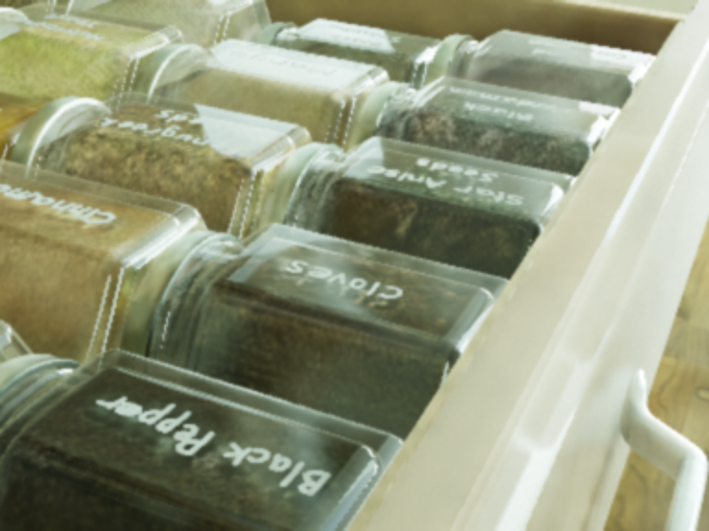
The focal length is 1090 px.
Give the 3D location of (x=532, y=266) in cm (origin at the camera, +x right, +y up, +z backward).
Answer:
(3.6, 0.0, -21.8)

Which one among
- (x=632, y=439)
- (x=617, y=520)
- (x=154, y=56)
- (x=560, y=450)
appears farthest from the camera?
(x=617, y=520)

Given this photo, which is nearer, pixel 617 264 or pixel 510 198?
pixel 617 264

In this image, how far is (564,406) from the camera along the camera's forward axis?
0.625 ft

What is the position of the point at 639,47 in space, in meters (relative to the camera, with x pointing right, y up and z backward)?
(0.136, 0.105, -0.515)

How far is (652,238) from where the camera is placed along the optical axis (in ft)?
0.855

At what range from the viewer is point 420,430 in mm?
214

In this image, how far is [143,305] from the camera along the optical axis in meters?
0.299

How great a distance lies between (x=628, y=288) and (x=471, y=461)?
0.089 meters

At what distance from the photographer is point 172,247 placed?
12.18 inches

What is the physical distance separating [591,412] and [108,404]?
10.3 cm

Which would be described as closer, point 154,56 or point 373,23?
point 154,56

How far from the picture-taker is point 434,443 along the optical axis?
0.541 feet

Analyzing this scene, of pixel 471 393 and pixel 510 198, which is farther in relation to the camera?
pixel 510 198

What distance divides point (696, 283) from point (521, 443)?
200.0 cm

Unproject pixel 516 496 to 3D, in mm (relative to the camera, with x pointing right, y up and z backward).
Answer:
(25, -36, -166)

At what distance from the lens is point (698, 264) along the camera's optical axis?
7.016 feet

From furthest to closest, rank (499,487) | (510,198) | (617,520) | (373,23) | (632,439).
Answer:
1. (617,520)
2. (373,23)
3. (510,198)
4. (632,439)
5. (499,487)

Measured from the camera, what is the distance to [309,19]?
58.0 cm

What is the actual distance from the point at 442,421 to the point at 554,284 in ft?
0.172

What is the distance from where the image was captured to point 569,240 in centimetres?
22.9

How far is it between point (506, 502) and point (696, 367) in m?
1.735
